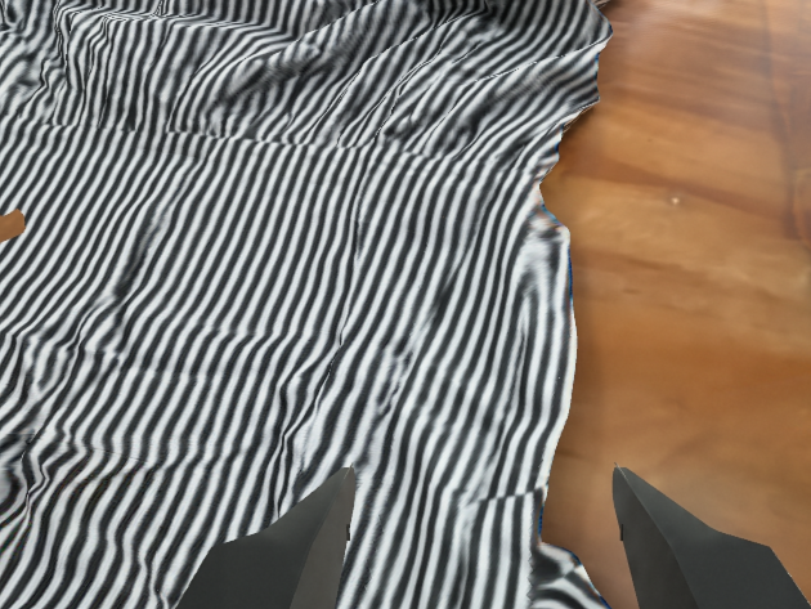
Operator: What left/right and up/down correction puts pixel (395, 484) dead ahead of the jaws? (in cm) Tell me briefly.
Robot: Correction is 2.7 cm to the left and 6.5 cm down.
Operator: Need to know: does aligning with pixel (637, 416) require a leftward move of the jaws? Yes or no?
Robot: No.
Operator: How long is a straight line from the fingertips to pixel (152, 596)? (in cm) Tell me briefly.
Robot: Around 16.5 cm to pixel (152, 596).
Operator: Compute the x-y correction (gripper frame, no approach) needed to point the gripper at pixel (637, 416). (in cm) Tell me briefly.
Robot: It's 6.5 cm to the right and 4.8 cm down.
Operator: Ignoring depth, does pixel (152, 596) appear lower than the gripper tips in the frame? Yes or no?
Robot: Yes.
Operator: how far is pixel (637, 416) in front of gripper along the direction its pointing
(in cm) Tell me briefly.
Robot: 13.2 cm forward.
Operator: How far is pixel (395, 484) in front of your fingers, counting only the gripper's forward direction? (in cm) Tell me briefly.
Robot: Around 11.0 cm forward.
